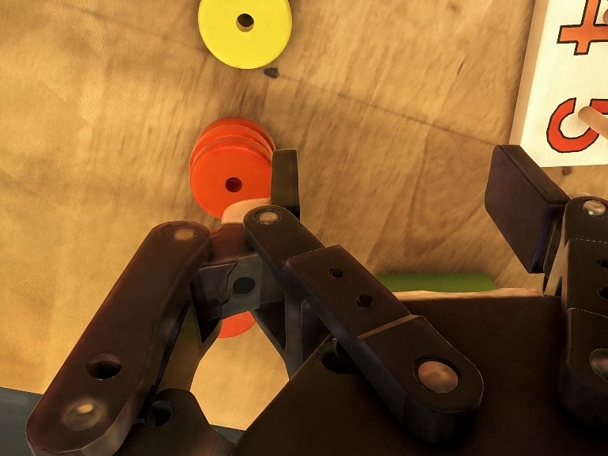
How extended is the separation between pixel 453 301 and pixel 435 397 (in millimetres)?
31

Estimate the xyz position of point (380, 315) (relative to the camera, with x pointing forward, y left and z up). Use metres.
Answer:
(0.088, -0.012, -0.014)

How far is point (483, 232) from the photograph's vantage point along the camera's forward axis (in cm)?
28.7

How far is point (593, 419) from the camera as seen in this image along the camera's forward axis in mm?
75

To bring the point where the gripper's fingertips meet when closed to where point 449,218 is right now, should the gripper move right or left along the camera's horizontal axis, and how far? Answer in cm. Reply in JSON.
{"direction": "right", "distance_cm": 4.8}

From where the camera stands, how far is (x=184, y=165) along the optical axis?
25.8 cm

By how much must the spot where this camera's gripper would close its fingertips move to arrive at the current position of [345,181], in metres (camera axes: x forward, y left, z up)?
(0.095, 0.006, 0.004)

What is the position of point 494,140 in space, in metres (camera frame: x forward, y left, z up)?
(0.260, -0.090, 0.041)

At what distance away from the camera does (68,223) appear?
0.27 metres

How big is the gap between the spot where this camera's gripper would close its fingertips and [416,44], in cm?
9.0

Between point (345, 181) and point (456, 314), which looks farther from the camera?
point (345, 181)

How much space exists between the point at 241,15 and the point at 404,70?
0.07m

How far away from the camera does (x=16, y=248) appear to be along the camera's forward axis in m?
0.28

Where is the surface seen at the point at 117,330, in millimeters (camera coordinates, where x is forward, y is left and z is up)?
(91, 31, -17)

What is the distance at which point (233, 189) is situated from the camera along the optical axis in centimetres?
23.4

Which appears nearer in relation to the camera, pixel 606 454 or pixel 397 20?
pixel 606 454

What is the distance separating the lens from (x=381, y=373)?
78 millimetres

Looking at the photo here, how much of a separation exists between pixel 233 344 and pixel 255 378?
30 millimetres

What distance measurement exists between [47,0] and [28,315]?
0.546ft

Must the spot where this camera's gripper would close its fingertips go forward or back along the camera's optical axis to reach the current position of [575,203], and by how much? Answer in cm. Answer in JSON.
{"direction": "back", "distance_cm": 4.5}

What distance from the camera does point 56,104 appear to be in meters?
0.24

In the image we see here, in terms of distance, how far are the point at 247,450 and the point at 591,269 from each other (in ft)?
0.22

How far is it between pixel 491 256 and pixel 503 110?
82mm

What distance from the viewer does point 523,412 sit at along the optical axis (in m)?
0.08

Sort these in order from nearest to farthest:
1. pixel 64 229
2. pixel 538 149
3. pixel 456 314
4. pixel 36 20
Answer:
pixel 456 314 → pixel 36 20 → pixel 538 149 → pixel 64 229

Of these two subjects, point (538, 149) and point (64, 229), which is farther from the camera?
point (64, 229)

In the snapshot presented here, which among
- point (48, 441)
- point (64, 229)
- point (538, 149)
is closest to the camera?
point (48, 441)
